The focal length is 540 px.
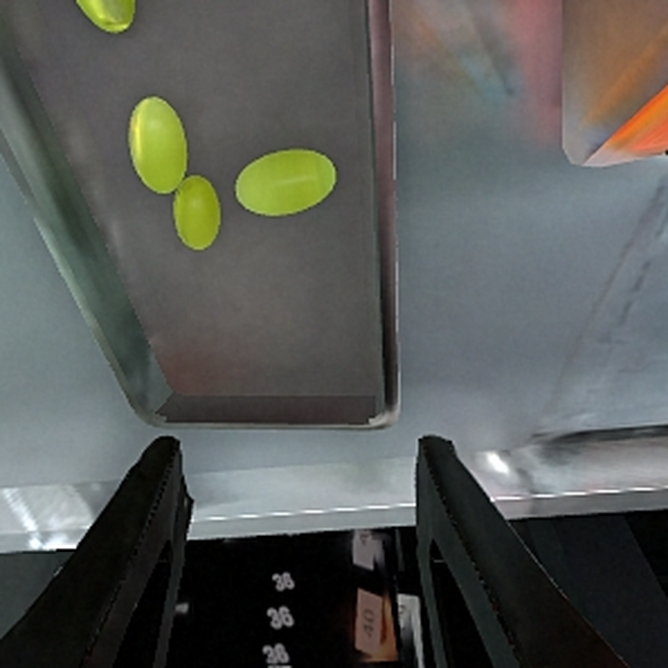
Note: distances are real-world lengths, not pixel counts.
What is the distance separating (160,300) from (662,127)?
172 millimetres

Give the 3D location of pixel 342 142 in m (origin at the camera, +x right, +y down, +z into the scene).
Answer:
(0.001, -0.064, 0.167)

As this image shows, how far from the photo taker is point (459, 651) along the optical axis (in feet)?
0.30

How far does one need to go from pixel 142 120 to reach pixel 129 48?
0.077 ft

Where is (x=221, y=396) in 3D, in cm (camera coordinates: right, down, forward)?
(-4.9, 2.1, 23.3)

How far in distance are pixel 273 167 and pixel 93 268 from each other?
0.07m

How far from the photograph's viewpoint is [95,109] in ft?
0.51

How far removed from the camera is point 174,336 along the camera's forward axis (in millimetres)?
221

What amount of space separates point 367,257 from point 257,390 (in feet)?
0.25

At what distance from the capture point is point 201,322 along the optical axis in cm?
21.7

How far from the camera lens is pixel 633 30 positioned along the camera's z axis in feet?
0.35

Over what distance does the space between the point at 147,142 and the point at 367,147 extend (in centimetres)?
6.8

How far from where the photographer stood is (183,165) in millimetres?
159

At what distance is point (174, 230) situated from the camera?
0.19 meters

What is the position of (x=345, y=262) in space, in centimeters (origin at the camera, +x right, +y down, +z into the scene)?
(0.2, -3.0, 20.0)

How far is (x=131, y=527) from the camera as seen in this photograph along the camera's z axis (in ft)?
0.25

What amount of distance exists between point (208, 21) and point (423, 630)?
71.7 cm

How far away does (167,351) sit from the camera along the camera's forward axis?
0.22 meters
